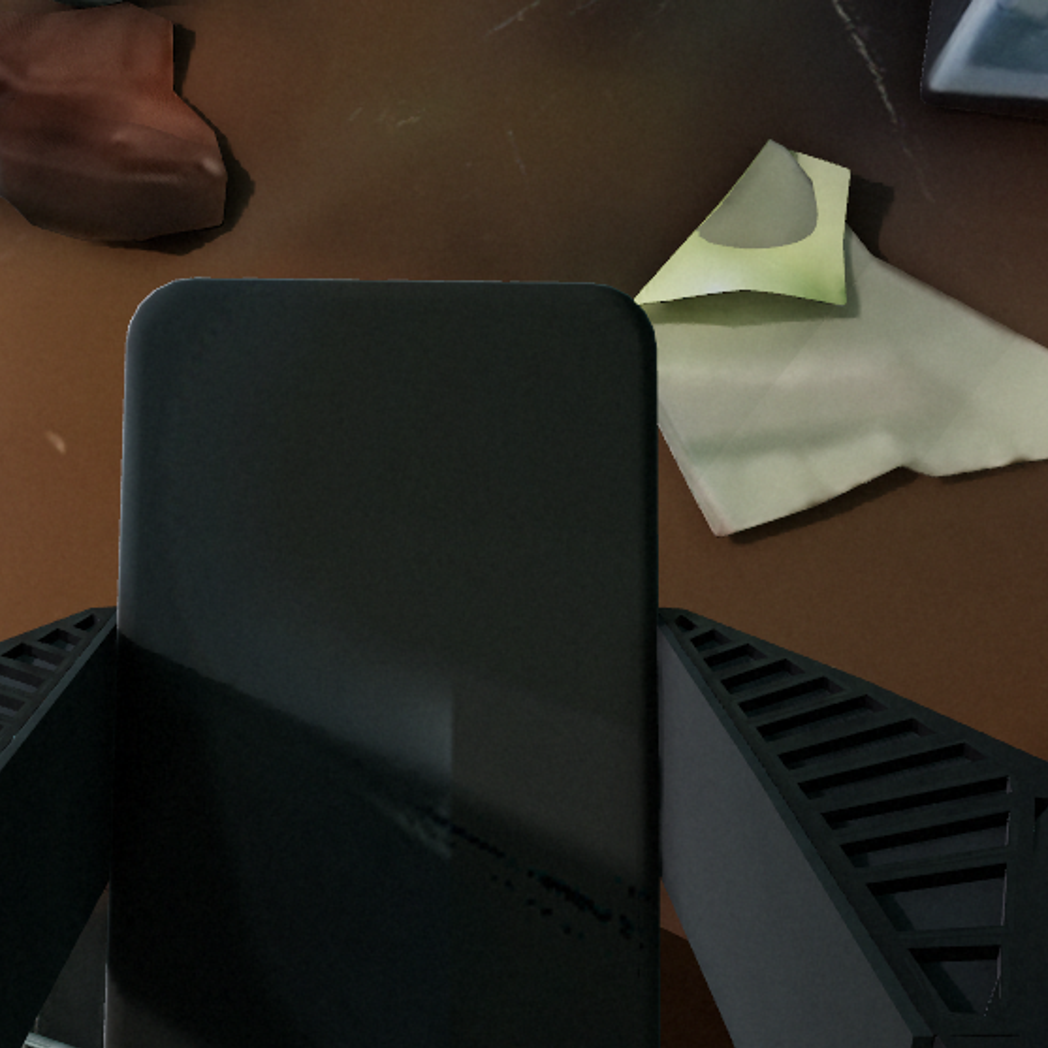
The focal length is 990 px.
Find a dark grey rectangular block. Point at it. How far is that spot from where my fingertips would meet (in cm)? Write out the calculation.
Where the fingertips would meet: at (389, 693), depth ≈ 12.5 cm
Dark grey rectangular block: at (458, 539), depth ≈ 11.0 cm
Forward = object depth − fingertip depth = 11.0 − 12.5 = -1.5 cm
Right of the fingertips ≈ 0.8 cm
Down from the fingertips ≈ -1.9 cm
Total distance = √(forward² + right² + down²) = √((-1.5)² + 0.8² + (-1.9)²) = 2.5 cm
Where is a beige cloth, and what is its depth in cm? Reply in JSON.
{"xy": [838, 403], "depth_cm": 26.4}
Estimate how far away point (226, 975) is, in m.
0.11
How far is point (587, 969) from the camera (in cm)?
10.7
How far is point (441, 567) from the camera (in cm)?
11.0
